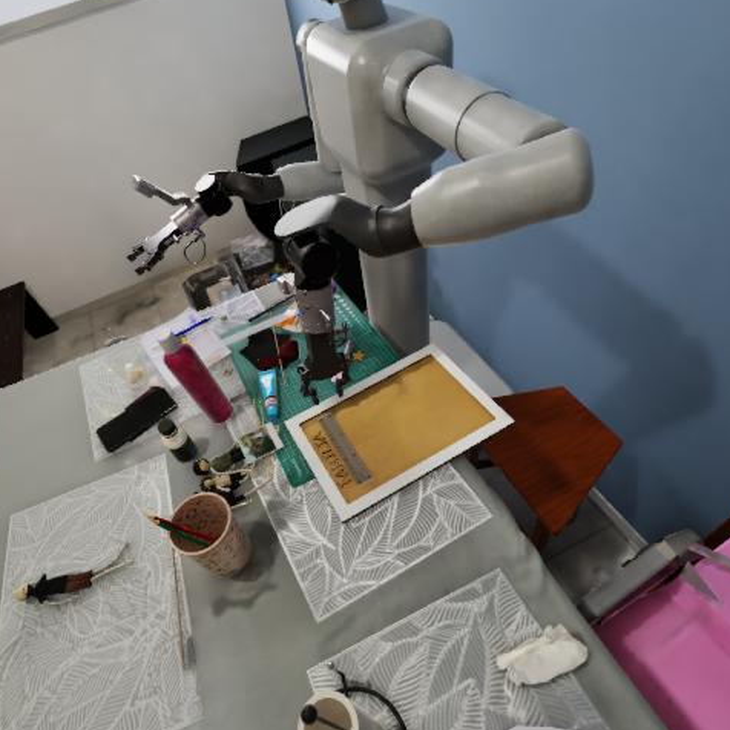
How much farther from the viewer is the white framed board located at <410, 416> than the surface at <365, 514>? Answer in a sentence.
Answer: The front-to-back separation from the surface at <365, 514> back to the white framed board located at <410, 416> is 4.4 inches.
Range to the magenta bottle located at <186, 361>? Answer in a sentence.
Answer: The magenta bottle located at <186, 361> appears at a camera distance of 30.0 inches.
Could you estimate how far the surface at <91, 664> is from the camera? Answer in a sentence.
Answer: Looking through the camera, the surface at <91, 664> is about 24.6 inches away.
Camera-to-leaf placemat located at <103, 701> range? Answer in a sentence.
Answer: From the look of it, the leaf placemat located at <103, 701> is 23.3 inches from the camera.
What's the distance to the surface at <474, 138> from the camera position? Answer in a sentence.
Answer: The camera is separated from the surface at <474, 138> by 24.5 inches.
Is it the case that the surface at <667, 86> is closer to the camera than the surface at <149, 261>? Answer yes or no.
Answer: yes
